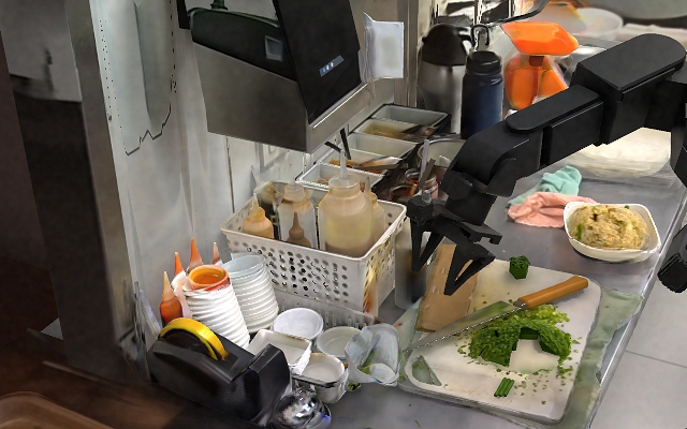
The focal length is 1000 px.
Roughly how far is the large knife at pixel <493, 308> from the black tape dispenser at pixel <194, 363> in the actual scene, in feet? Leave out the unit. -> 1.6
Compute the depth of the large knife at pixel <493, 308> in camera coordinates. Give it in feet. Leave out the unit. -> 5.0
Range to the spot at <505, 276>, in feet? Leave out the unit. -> 5.3
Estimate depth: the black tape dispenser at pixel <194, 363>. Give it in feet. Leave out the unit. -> 4.4
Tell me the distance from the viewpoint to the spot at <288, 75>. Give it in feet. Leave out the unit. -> 4.0
